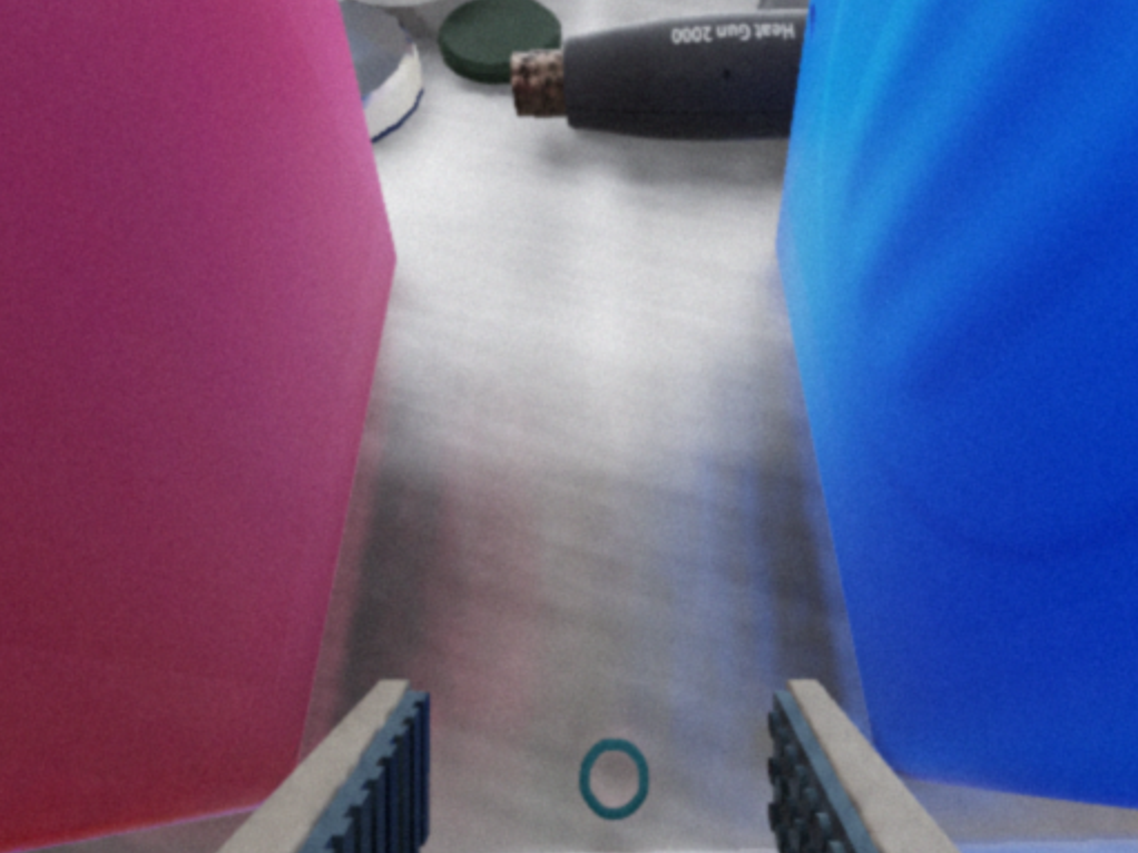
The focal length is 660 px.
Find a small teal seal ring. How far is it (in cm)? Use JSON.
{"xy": [600, 744], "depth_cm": 22.1}
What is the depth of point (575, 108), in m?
0.37
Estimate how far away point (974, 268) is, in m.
0.16
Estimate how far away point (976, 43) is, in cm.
15.9
